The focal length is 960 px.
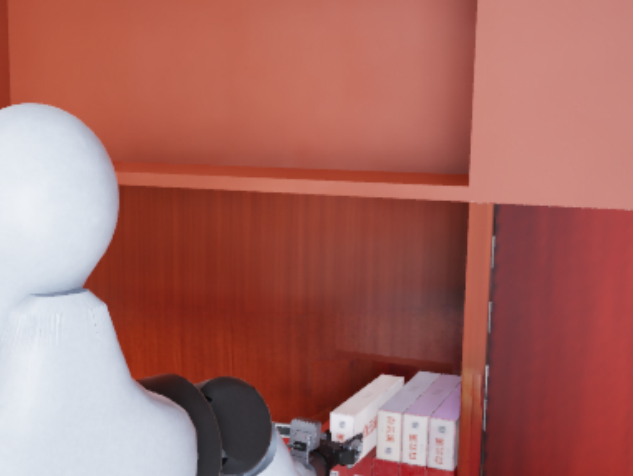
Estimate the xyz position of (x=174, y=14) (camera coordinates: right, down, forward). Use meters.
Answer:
(-0.312, -0.492, 2.100)

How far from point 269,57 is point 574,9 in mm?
716

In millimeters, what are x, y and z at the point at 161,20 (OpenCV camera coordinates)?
(-344, -481, 2114)

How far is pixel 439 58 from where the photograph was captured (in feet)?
6.25

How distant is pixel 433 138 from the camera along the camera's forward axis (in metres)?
1.93

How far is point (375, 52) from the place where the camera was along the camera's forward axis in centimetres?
194.9

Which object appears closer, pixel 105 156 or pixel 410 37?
pixel 105 156

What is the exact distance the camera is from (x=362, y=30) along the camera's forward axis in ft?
6.41

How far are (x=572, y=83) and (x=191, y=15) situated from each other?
90.5 cm

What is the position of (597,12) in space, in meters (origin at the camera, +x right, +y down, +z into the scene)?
(0.427, -0.344, 1.506)

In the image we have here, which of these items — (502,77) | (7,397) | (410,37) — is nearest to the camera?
(7,397)

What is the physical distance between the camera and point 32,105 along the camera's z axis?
773mm

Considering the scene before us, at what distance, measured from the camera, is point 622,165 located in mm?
1519

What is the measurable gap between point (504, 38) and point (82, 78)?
1.06 metres

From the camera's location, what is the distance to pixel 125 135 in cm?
218.2

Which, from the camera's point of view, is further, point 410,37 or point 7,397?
point 410,37

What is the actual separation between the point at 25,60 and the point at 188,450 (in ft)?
5.36

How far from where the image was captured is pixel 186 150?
6.986 feet

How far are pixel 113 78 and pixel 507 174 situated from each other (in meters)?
1.01

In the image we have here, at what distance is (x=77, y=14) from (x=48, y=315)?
1.59 m

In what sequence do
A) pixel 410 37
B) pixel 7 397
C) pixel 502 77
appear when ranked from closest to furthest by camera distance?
pixel 7 397
pixel 502 77
pixel 410 37

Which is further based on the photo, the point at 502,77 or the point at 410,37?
the point at 410,37

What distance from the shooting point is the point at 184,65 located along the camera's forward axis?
2106 millimetres
